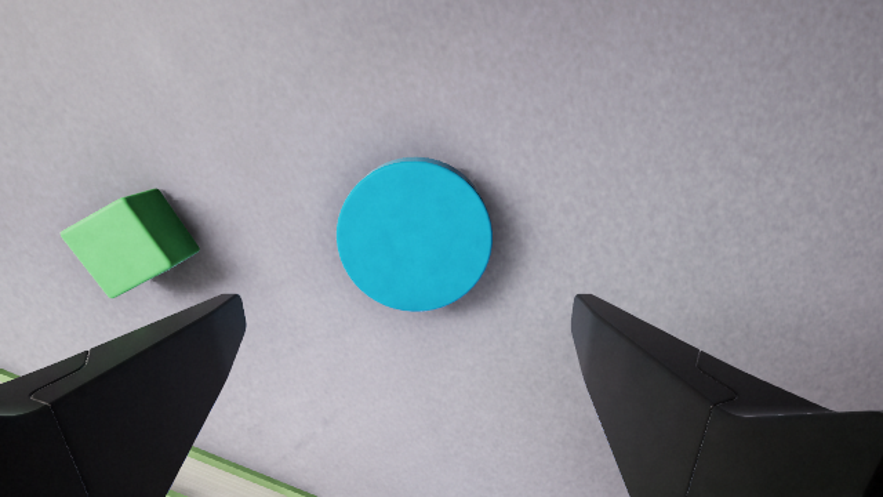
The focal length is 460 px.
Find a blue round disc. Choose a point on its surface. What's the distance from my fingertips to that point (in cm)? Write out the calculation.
Where the fingertips would meet: pixel (408, 313), depth ≈ 11.7 cm
Blue round disc: pixel (413, 265), depth ≈ 15.9 cm
Forward = object depth - fingertip depth = 15.9 - 11.7 = 4.2 cm
Right of the fingertips ≈ -0.1 cm
Down from the fingertips ≈ -1.0 cm
Distance = √(forward² + right² + down²) = √(4.2² + (-0.1)² + (-1.0)²) = 4.3 cm
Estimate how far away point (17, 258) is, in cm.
17.6
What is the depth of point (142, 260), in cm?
15.4
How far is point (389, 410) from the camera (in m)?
0.195
